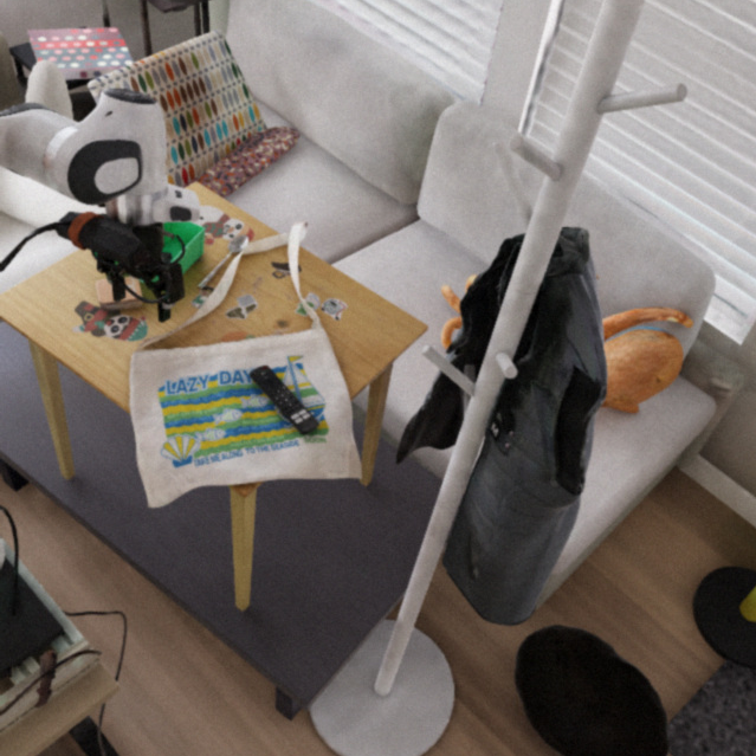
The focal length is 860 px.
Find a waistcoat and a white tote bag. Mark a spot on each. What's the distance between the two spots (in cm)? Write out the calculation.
Waistcoat: pixel (497, 554), depth: about 142.2 cm
White tote bag: pixel (186, 389), depth: about 143.0 cm
Offset in the image plane: about 58.6 cm
Depth offset = 143.0 - 142.2 = 0.8 cm
Straight-line distance = sqrt(offset in the image plane^2 + depth offset^2) = sqrt(58.6^2 + 0.8^2) = 58.6 cm
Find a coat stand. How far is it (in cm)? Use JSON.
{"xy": [402, 678], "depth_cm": 212.8}
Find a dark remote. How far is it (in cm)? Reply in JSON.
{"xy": [289, 400], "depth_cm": 143.2}
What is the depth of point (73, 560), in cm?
220.7
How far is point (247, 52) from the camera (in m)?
2.798
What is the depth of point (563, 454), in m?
1.193
